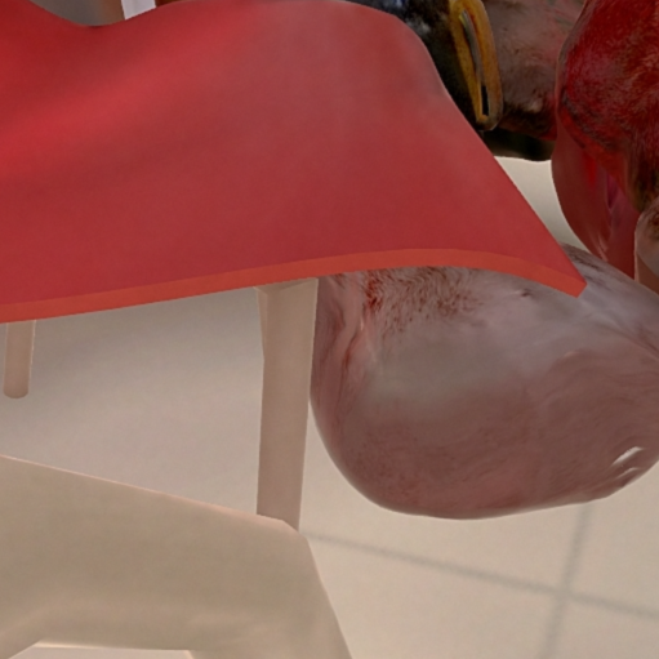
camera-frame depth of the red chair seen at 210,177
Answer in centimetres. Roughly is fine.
About 31 cm

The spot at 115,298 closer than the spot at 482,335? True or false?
True

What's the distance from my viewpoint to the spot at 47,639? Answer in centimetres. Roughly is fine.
About 10 cm

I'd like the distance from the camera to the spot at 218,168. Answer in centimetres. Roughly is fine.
About 32 cm

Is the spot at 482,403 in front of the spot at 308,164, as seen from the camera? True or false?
False

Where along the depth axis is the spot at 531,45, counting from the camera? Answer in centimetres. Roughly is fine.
About 64 cm

